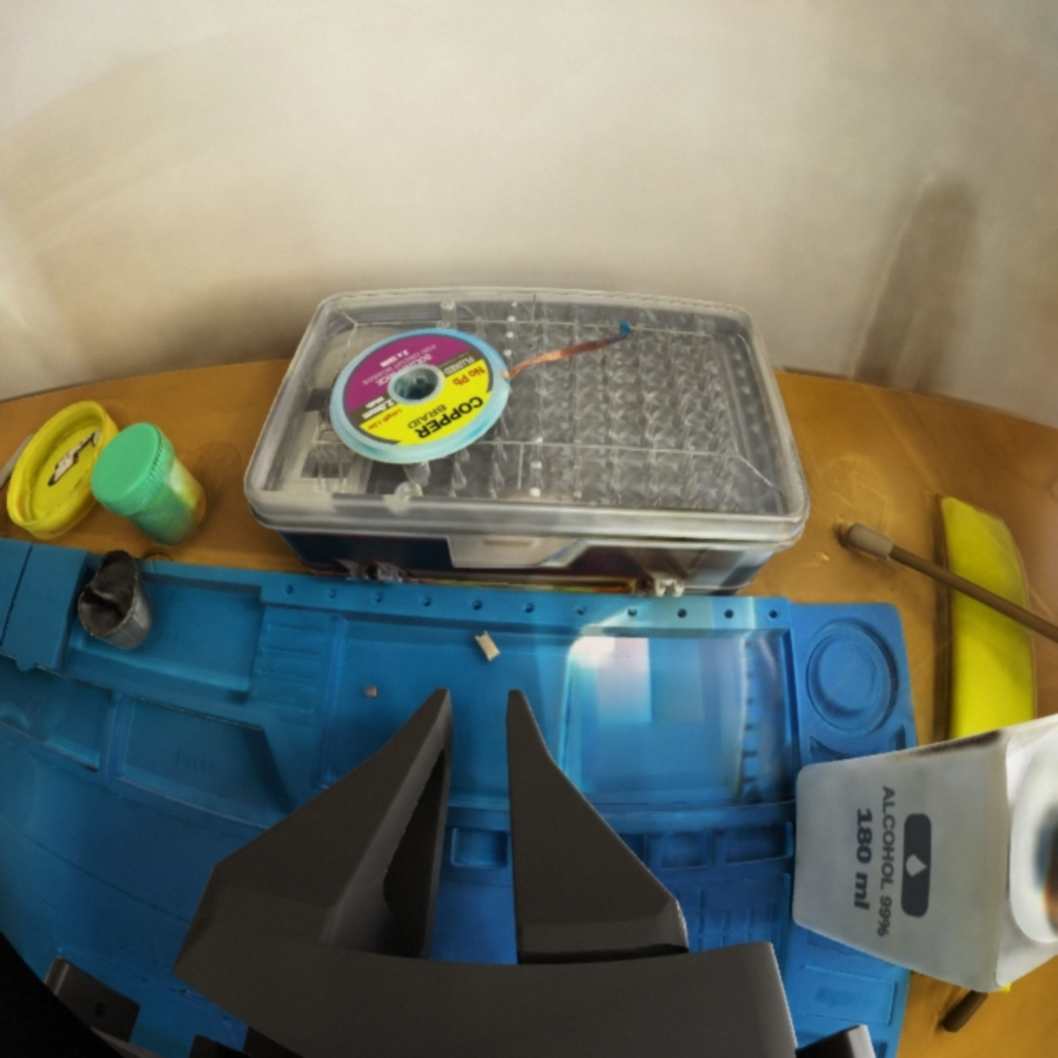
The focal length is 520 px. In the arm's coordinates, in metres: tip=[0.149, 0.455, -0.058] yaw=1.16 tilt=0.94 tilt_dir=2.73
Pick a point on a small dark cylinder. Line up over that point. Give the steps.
Small dark cylinder: pixel (119, 587)
Where the gripper would land: (488, 718)
Error right in the image ~ -0.145 m
Error up in the image ~ 0.034 m
Image right, in the arm's axes = (cos(yaw), sin(yaw)) = (cos(1.16), sin(1.16)) = (0.399, 0.917)
Image up, in the arm's axes = (-sin(yaw), cos(yaw)) = (-0.917, 0.399)
Move = error right * image right + error up * image up = -0.145 * (0.399, 0.917) + 0.034 * (-0.917, 0.399) = (-0.089, -0.119) m
Goal = tip + move = (0.149, 0.455) + (-0.089, -0.119) = (0.060, 0.336) m
Length of the move = sqrt((-0.089)**2 + (-0.119)**2) = 0.149 m
Lined up to begin with (within 0.02 m)? 0.149 >= 0.02, so no
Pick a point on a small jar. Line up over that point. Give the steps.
Small jar: pixel (166, 521)
Where the gripper would land: (488, 718)
Error right in the image ~ -0.122 m
Error up in the image ~ 0.058 m
Image right, in the arm's axes = (cos(yaw), sin(yaw)) = (cos(1.16), sin(1.16)) = (0.399, 0.917)
Image up, in the arm's axes = (-sin(yaw), cos(yaw)) = (-0.917, 0.399)
Move = error right * image right + error up * image up = -0.122 * (0.399, 0.917) + 0.058 * (-0.917, 0.399) = (-0.102, -0.089) m
Goal = tip + move = (0.149, 0.455) + (-0.102, -0.089) = (0.047, 0.366) m
Length of the move = sqrt((-0.102)**2 + (-0.089)**2) = 0.135 m
Lined up to begin with (within 0.02 m)? 0.135 >= 0.02, so no
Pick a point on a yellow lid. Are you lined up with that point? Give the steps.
Yellow lid: pixel (58, 431)
Where the gripper would land: (488, 718)
Error right in the image ~ -0.242 m
Error up in the image ~ 0.120 m
Image right, in the arm's axes = (cos(yaw), sin(yaw)) = (cos(1.16), sin(1.16)) = (0.399, 0.917)
Image up, in the arm's axes = (-sin(yaw), cos(yaw)) = (-0.917, 0.399)
Move = error right * image right + error up * image up = -0.242 * (0.399, 0.917) + 0.120 * (-0.917, 0.399) = (-0.207, -0.174) m
Goal = tip + move = (0.149, 0.455) + (-0.207, -0.174) = (-0.058, 0.281) m
Length of the move = sqrt((-0.207)**2 + (-0.174)**2) = 0.270 m
Lined up (within 0.02 m)? 0.270 >= 0.02, so no
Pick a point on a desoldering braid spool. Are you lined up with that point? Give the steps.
Desoldering braid spool: pixel (447, 379)
Where the gripper would land: (488, 718)
Error right in the image ~ -0.010 m
Error up in the image ~ 0.078 m
Image right, in the arm's axes = (cos(yaw), sin(yaw)) = (cos(1.16), sin(1.16)) = (0.399, 0.917)
Image up, in the arm's axes = (-sin(yaw), cos(yaw)) = (-0.917, 0.399)
Move = error right * image right + error up * image up = -0.010 * (0.399, 0.917) + 0.078 * (-0.917, 0.399) = (-0.076, 0.022) m
Goal = tip + move = (0.149, 0.455) + (-0.076, 0.022) = (0.073, 0.477) m
Length of the move = sqrt((-0.076)**2 + 0.022**2) = 0.079 m
Lined up (within 0.02 m)? 0.079 >= 0.02, so no
